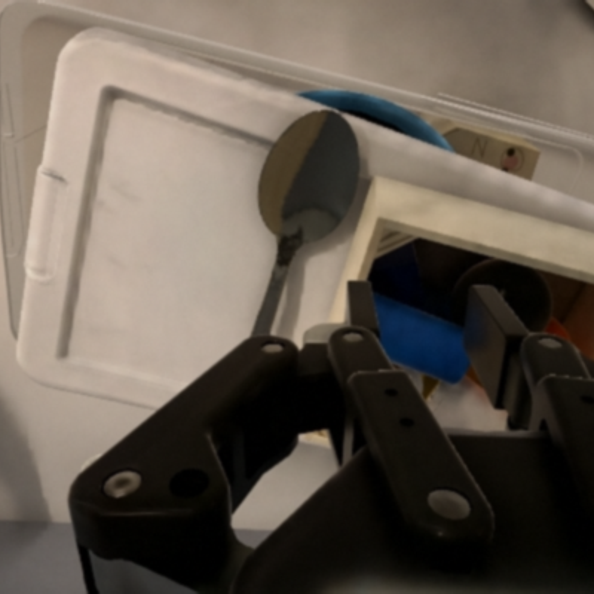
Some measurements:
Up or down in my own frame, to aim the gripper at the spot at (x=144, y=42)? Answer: up
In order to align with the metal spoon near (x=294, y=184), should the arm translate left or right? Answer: left
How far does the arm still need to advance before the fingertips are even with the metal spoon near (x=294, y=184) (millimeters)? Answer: approx. 117 mm
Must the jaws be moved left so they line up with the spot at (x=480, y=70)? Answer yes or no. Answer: no
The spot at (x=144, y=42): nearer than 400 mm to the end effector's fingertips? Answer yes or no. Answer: yes
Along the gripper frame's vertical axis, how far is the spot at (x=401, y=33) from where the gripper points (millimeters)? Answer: up 95 mm
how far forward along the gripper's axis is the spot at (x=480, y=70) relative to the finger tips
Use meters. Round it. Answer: approx. 0.23 m
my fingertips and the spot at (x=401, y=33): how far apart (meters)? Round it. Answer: approx. 0.25 m
